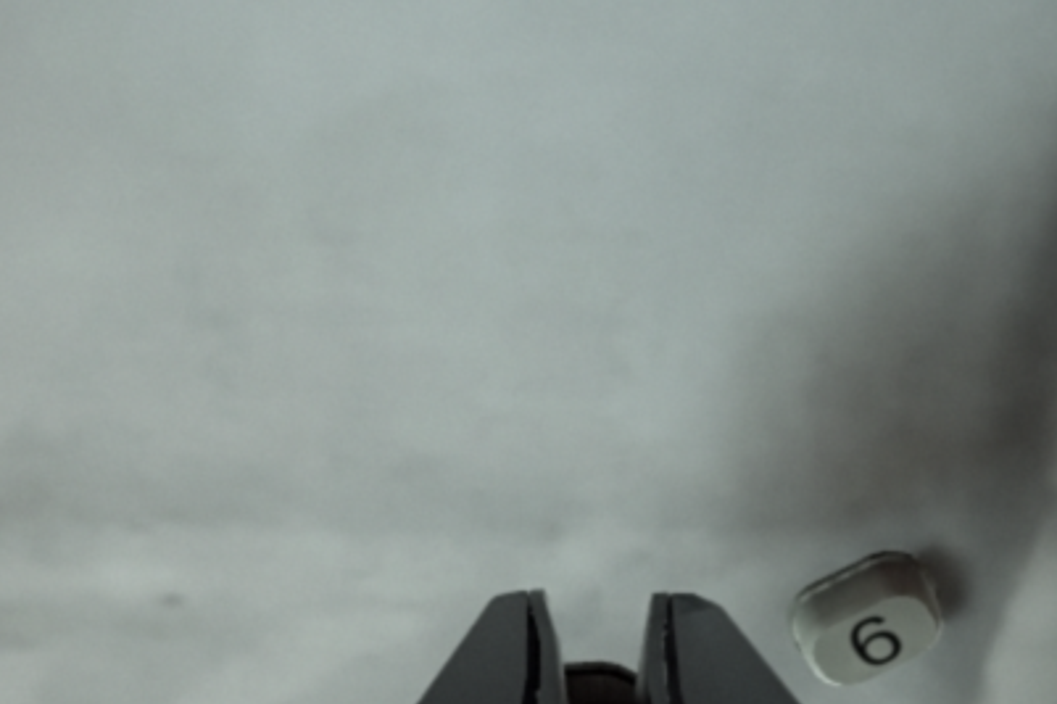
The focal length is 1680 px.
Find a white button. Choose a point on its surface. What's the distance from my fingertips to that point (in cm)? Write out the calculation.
Where the fingertips would meet: pixel (590, 685), depth ~ 10.4 cm
White button: pixel (826, 626), depth ~ 12.4 cm
Ahead = object depth - fingertip depth = 12.4 - 10.4 = 2.0 cm
Right of the fingertips ~ 1.8 cm
Down from the fingertips ~ -0.2 cm
Straight-line distance = sqrt(ahead**2 + right**2 + down**2) = sqrt(2.0**2 + 1.8**2 + (-0.2)**2) = 2.7 cm
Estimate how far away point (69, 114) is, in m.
0.106
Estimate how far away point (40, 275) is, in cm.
11.1
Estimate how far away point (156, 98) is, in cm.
10.6
